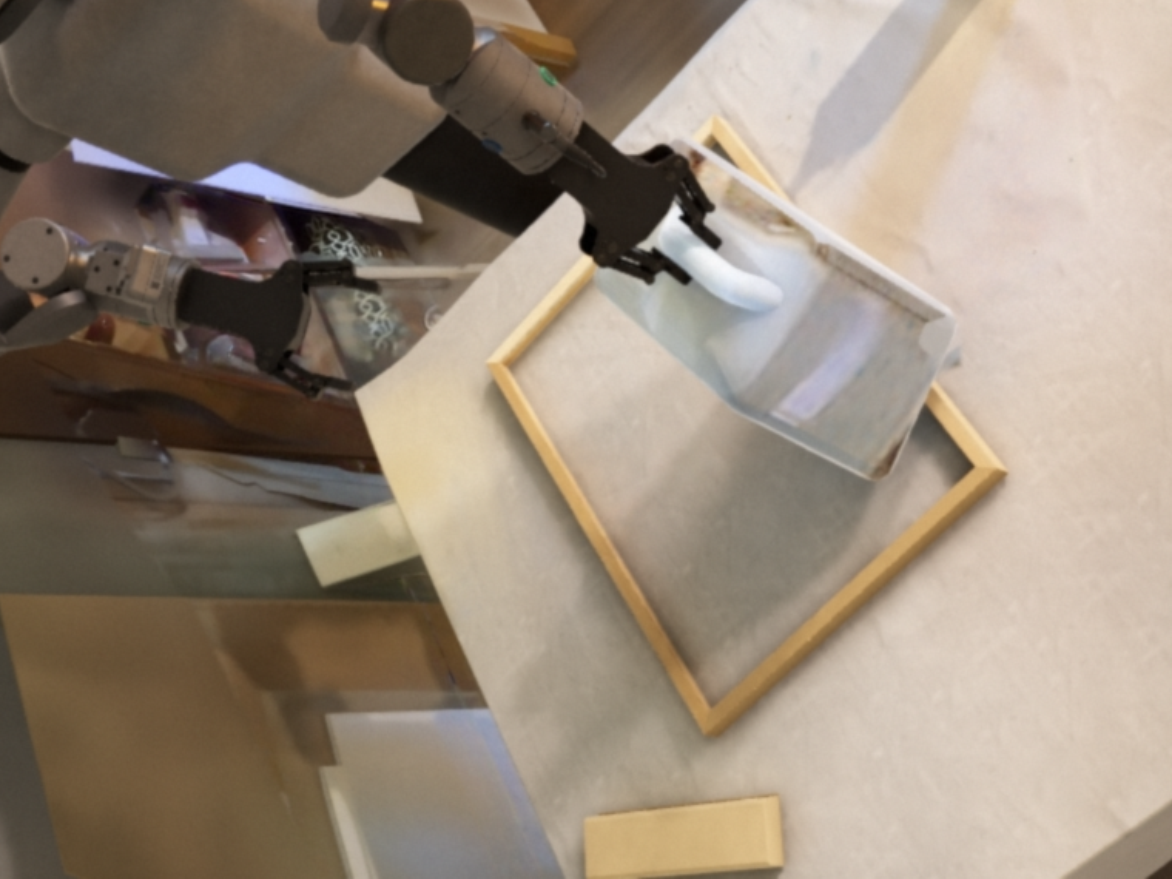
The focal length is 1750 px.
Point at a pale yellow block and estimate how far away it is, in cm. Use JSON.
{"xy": [616, 842], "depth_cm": 140.2}
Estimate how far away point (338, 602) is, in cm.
230.7
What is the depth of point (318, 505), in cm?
254.8
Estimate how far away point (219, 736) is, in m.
2.043
